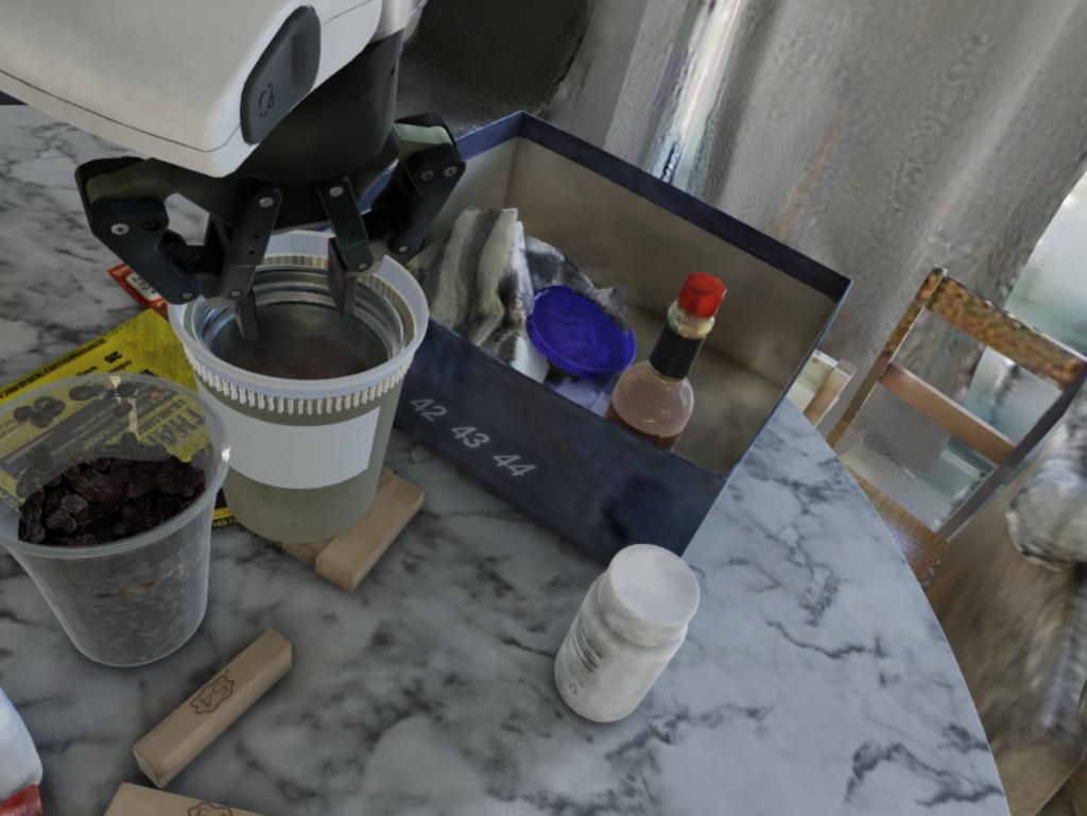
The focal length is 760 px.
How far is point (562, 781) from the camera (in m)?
0.380
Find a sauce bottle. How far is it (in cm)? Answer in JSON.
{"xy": [661, 415], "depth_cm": 43.7}
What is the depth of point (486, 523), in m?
0.481
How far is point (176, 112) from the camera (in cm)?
15.2
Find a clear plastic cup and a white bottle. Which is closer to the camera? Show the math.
Clear plastic cup: pixel (148, 430), depth ≈ 32.2 cm
White bottle: pixel (583, 667), depth ≈ 38.0 cm
Depths: 32.2 < 38.0
Answer: clear plastic cup
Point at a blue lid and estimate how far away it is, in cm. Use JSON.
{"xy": [587, 332], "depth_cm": 54.4}
